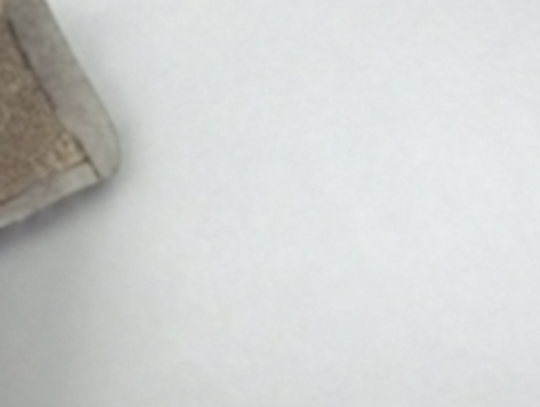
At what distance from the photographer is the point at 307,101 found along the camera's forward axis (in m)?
0.419

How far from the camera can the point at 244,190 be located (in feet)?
1.296

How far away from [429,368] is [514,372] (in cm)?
2.2

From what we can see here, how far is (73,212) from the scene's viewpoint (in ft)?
1.252

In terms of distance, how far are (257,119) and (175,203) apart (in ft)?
0.132

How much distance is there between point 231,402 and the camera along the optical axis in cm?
35.4

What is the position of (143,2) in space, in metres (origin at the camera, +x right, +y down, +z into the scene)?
(-0.039, -0.062, 0.434)

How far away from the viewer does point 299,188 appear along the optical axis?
39.8 centimetres

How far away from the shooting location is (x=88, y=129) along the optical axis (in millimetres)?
385

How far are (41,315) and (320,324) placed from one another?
73 mm

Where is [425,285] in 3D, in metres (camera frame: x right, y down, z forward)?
(0.042, 0.022, 0.385)

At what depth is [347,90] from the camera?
424 millimetres

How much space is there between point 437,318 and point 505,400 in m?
0.028

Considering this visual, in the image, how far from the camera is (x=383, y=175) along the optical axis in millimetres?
406

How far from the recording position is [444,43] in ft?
1.449

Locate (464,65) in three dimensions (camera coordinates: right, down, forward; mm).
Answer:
(59, -42, 437)
